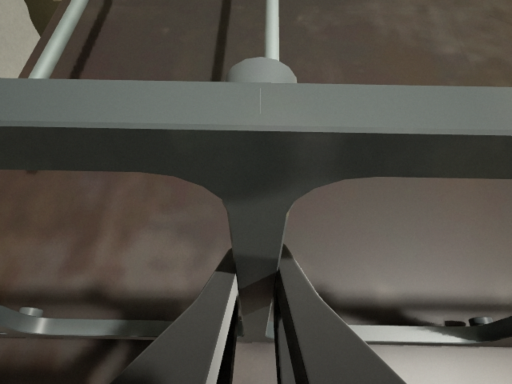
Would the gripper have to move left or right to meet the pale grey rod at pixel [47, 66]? Left.
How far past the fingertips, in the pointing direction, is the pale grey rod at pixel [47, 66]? 115 mm.
